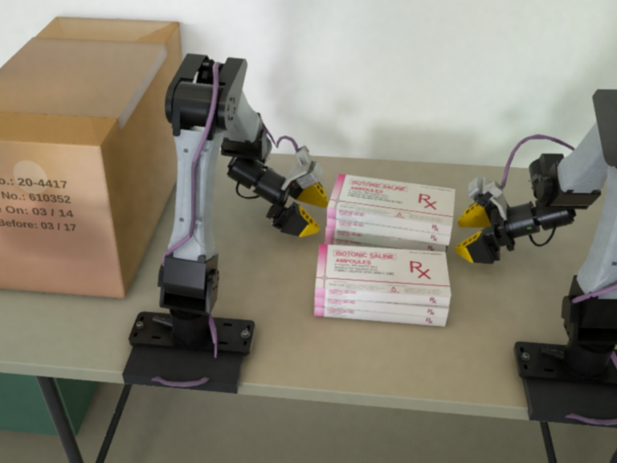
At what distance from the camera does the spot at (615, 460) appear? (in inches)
46.2

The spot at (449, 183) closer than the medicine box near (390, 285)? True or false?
False

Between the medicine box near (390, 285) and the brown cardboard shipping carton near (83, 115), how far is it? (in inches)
22.5

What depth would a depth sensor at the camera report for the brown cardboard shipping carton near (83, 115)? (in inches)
40.8

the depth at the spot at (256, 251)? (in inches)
49.5

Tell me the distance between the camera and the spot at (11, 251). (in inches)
43.5

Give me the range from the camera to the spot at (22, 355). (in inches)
41.2

